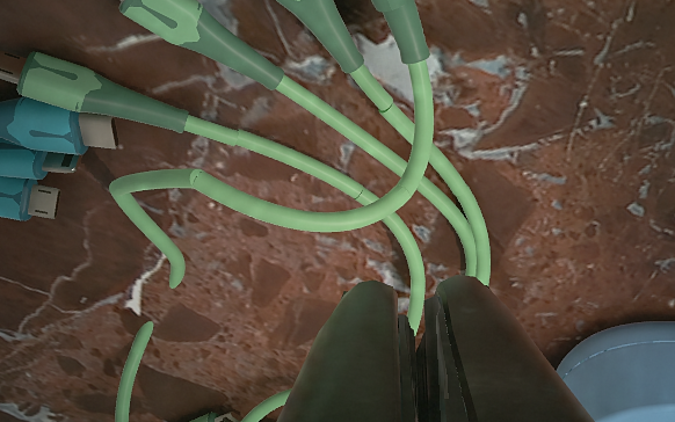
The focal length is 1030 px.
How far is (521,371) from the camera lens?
6.6 centimetres

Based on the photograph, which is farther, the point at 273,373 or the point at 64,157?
the point at 273,373

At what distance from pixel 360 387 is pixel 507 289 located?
192 millimetres

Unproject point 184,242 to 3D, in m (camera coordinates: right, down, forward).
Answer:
(-0.037, 0.008, 0.250)

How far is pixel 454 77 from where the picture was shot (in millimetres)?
212

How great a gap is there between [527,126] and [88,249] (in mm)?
111

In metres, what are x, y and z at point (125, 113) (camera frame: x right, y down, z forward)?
(-0.044, -0.020, 0.214)

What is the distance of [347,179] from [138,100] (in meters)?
0.05

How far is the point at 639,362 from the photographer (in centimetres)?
24.3

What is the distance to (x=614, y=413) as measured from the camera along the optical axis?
0.24m

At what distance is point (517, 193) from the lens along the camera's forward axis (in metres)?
0.23

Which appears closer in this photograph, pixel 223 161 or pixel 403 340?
pixel 403 340

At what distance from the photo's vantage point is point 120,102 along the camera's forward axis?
0.21 m

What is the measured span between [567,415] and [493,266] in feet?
0.62

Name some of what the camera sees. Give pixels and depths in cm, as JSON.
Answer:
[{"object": "teal charging cable", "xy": [21, 144], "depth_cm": 22.1}]

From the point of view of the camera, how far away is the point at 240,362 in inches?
11.00

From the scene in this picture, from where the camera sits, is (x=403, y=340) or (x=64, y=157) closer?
(x=403, y=340)

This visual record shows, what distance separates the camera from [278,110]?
22.1 centimetres
